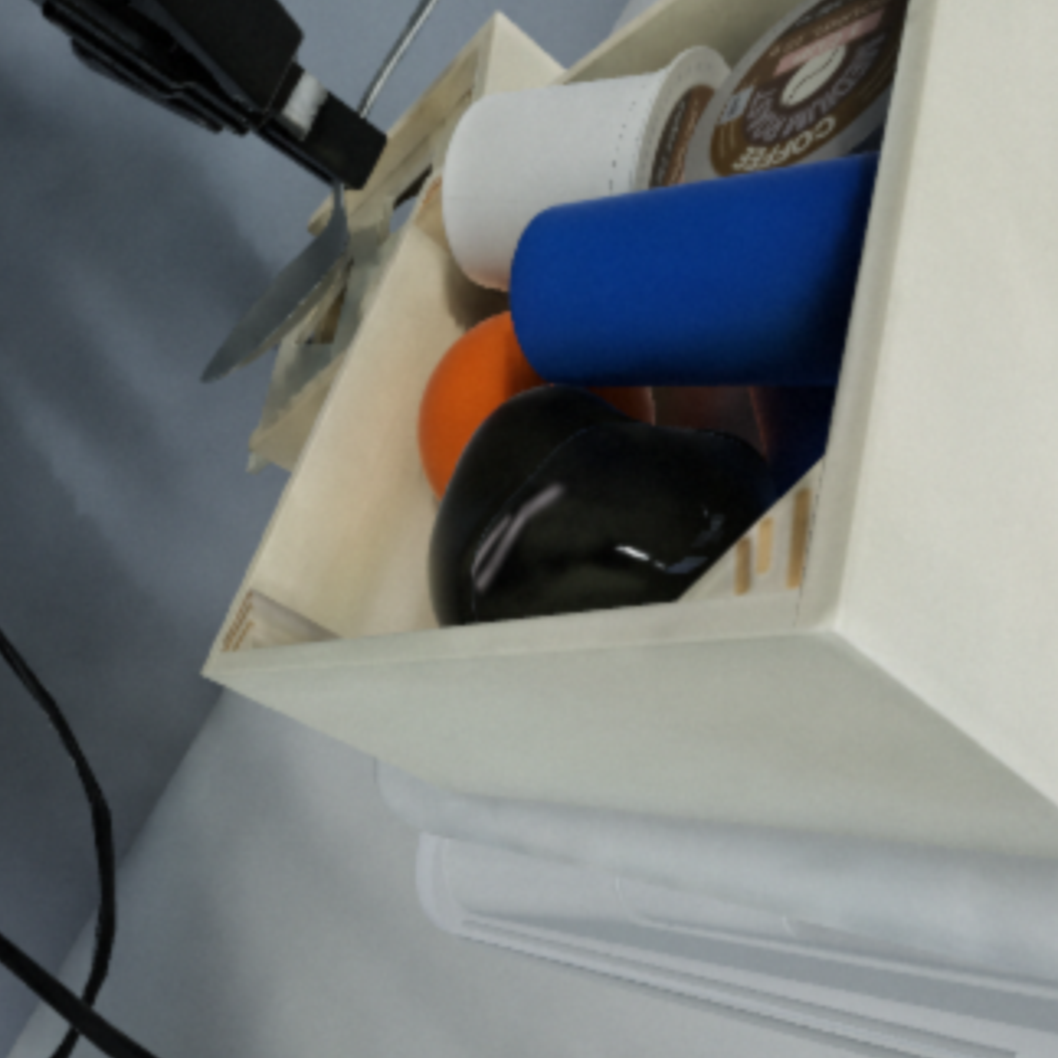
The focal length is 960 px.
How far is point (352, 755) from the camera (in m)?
0.506
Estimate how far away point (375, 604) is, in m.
0.199
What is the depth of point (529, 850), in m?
0.196
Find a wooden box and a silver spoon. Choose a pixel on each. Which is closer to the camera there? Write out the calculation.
Wooden box: at (1007, 633), depth ≈ 9.4 cm
Silver spoon: at (299, 293), depth ≈ 35.2 cm
Depths: 9.4 < 35.2
Closer: wooden box
